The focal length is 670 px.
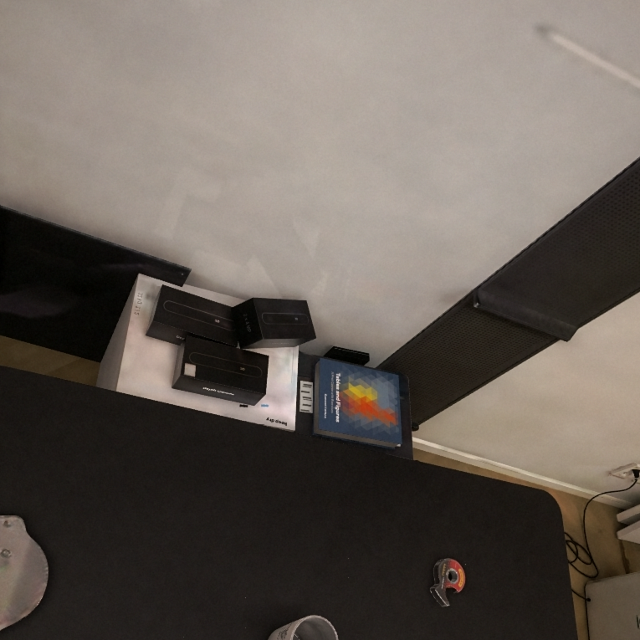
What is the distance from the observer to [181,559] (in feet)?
3.786

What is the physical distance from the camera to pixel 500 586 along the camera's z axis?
4.611ft

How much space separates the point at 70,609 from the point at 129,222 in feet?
2.673

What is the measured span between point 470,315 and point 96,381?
43.96 inches

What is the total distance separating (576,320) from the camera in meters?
1.652

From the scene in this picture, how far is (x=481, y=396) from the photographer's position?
6.720 ft

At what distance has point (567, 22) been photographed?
1001mm

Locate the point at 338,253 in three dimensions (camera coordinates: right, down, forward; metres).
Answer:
(0.042, -0.151, 1.525)

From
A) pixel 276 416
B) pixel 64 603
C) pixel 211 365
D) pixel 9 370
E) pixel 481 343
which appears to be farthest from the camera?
pixel 481 343

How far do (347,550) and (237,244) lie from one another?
0.707 meters

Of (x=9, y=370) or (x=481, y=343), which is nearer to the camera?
(x=9, y=370)

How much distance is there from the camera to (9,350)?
76.29 inches

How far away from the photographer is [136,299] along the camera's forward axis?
1576mm

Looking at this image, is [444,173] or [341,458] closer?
[444,173]

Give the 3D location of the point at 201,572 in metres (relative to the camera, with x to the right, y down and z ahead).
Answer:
(-0.206, 0.438, 1.158)

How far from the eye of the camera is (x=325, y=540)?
128.4 centimetres

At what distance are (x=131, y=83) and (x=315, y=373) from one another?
880 mm
